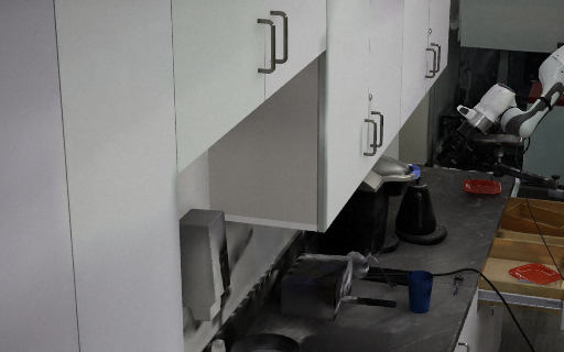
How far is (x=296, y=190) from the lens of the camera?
2.92 metres

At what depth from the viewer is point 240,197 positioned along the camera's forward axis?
2980 millimetres

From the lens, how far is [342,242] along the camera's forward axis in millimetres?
3877

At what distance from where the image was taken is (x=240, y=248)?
129.95 inches

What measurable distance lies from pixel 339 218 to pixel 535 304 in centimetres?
73.0

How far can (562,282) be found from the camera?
13.309ft

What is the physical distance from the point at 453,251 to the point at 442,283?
26.6 centimetres

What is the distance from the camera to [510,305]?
12.785 ft

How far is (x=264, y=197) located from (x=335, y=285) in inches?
22.13

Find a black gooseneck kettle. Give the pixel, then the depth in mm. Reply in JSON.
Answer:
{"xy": [416, 215], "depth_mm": 3928}

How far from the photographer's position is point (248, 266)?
11.116 feet

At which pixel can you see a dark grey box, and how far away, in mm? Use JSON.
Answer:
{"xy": [311, 285], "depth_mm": 3419}

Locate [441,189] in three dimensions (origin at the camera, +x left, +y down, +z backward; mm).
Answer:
(-634, 55, -4507)

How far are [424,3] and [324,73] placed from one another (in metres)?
1.27

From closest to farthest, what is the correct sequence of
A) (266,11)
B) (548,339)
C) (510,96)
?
(266,11) → (510,96) → (548,339)

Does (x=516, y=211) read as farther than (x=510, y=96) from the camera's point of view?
Yes

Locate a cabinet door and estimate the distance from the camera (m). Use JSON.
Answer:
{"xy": [239, 91], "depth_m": 2.194}

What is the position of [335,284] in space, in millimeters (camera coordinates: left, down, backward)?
(-161, 326, -3405)

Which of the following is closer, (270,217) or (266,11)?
(266,11)

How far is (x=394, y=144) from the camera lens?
5.32 meters
